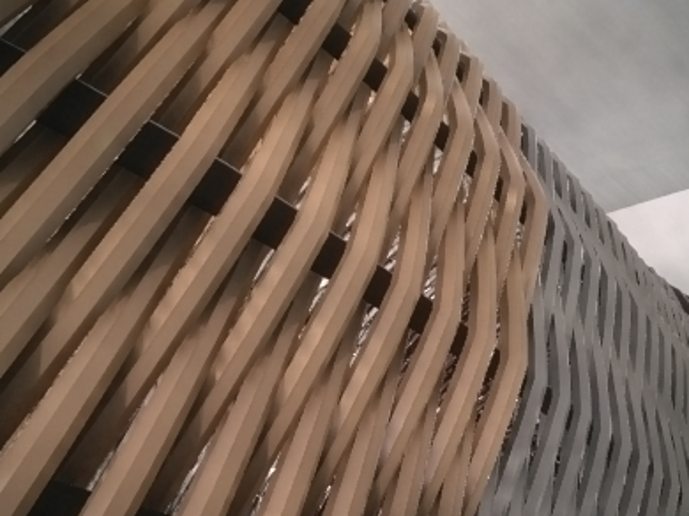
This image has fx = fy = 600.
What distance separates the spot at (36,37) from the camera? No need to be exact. The depth is 0.08 meters.
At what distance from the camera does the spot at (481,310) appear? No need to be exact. About 0.11 meters from the camera.
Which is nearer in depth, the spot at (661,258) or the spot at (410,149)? The spot at (410,149), by the look of it.
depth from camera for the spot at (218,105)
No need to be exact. Roughly 0.09 meters from the viewpoint.
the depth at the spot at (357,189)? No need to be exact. The spot at (357,189) sits about 0.10 meters away.
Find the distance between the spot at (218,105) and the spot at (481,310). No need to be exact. ~0.06 meters
